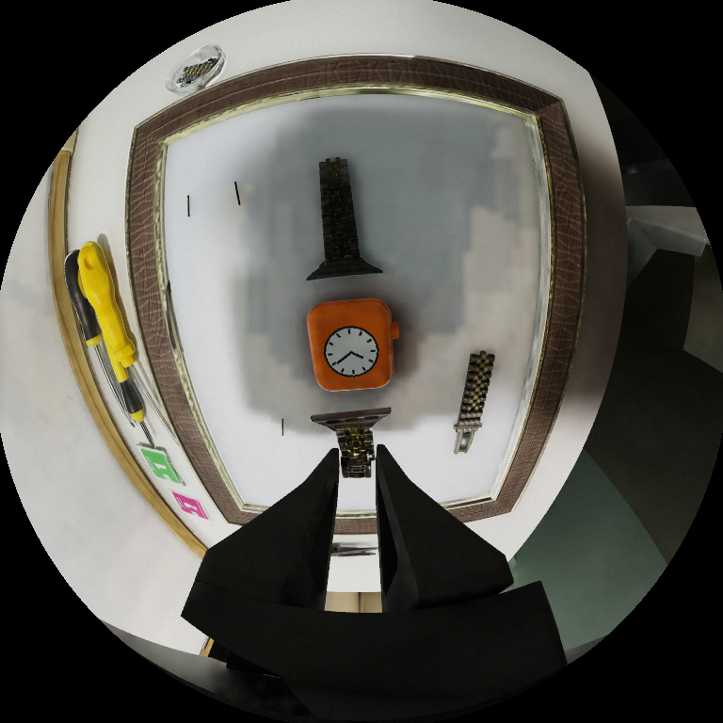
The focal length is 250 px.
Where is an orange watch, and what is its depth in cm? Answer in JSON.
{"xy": [353, 336], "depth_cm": 10.2}
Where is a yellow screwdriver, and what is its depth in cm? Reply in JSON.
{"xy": [93, 257], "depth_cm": 8.3}
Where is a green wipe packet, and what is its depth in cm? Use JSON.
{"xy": [159, 469], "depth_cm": 16.4}
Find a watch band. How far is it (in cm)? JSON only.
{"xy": [360, 438], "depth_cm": 10.1}
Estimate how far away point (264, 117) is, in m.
0.073
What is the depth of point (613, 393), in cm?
68.1
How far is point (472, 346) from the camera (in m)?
0.117
